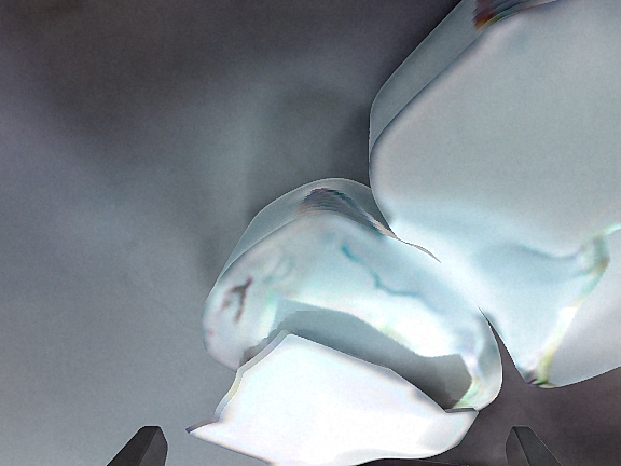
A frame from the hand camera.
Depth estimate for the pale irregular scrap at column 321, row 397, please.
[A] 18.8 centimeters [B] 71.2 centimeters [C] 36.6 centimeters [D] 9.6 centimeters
D
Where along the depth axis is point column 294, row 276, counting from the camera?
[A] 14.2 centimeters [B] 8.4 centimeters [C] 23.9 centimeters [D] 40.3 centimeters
B
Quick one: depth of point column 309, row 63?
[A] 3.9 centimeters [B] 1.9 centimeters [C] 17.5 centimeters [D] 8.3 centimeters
D
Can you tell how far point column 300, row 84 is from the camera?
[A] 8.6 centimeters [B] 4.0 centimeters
A
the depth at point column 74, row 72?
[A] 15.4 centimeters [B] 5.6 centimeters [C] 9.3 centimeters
C
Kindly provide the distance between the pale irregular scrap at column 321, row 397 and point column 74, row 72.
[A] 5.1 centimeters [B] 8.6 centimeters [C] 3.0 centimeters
B
